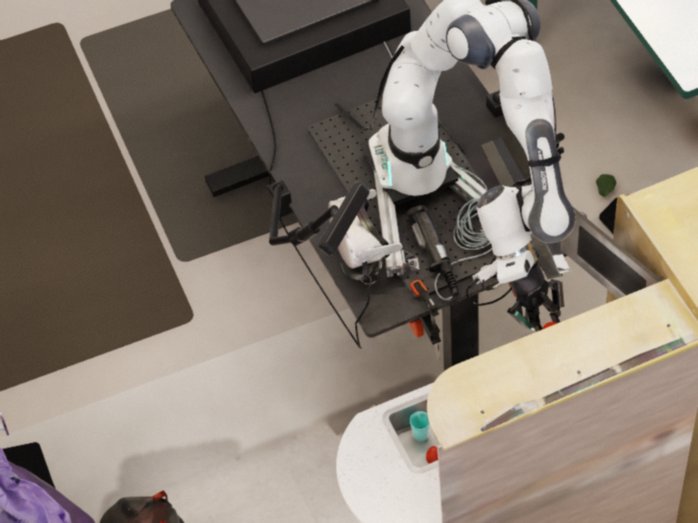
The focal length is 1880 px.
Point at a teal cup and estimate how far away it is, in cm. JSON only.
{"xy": [420, 425], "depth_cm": 440.6}
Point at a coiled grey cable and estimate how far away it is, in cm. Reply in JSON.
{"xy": [483, 241], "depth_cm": 441.5}
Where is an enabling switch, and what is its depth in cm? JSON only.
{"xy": [424, 219], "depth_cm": 445.5}
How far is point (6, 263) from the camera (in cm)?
538.0
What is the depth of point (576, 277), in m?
5.26
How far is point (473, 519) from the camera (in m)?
4.13
